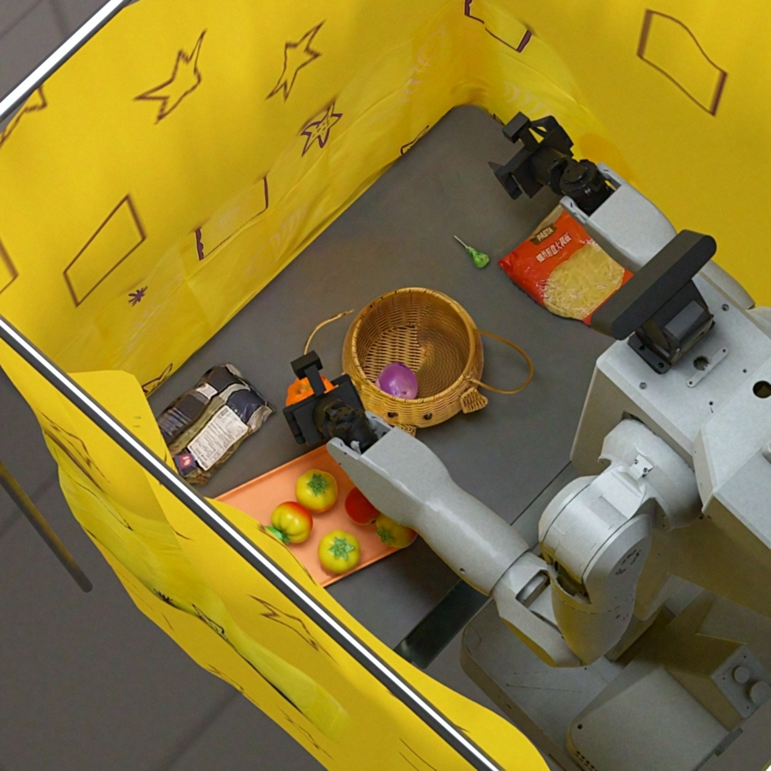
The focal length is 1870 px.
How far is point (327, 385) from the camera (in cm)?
302.1
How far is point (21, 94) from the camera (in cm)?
213.9
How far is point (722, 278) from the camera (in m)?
2.85
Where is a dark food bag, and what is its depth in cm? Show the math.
Location: (209, 444)
Endpoints: (181, 395), (236, 449)
Size in pixels = √((236 - 181)² + (449 - 395)²) = 77 px
Actual size ≈ 13.3 cm
Depth = focal length × actual size / size in pixels = 1870 × 13.3 / 77 = 323.0 cm
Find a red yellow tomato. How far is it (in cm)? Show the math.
Location: (342, 545)
Endpoints: (323, 536), (354, 566)
Size in pixels = √((354 - 323)² + (566 - 536)²) = 43 px
Actual size ≈ 7.2 cm
Depth = focal length × actual size / size in pixels = 1870 × 7.2 / 43 = 313.1 cm
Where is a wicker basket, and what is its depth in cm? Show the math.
Location: (435, 323)
Endpoints: (356, 316), (481, 407)
Size in pixels = √((481 - 356)² + (407 - 316)²) = 155 px
Actual size ≈ 26.1 cm
Depth = focal length × actual size / size in pixels = 1870 × 26.1 / 155 = 314.9 cm
